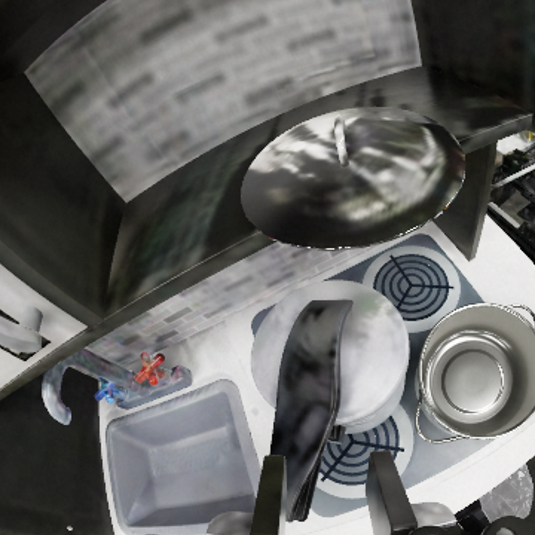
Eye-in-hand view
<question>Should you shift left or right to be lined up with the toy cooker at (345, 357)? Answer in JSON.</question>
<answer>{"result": "right"}</answer>
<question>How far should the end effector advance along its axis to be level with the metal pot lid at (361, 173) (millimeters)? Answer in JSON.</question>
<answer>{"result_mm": 40}</answer>
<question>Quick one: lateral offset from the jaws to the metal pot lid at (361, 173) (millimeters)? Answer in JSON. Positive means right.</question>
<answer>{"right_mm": 17}</answer>
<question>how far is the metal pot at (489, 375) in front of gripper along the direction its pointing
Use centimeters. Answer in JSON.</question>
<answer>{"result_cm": 14.8}</answer>
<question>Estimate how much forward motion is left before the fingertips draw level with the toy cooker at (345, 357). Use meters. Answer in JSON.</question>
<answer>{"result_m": 0.114}</answer>
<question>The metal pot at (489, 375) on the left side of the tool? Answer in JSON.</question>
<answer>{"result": false}</answer>
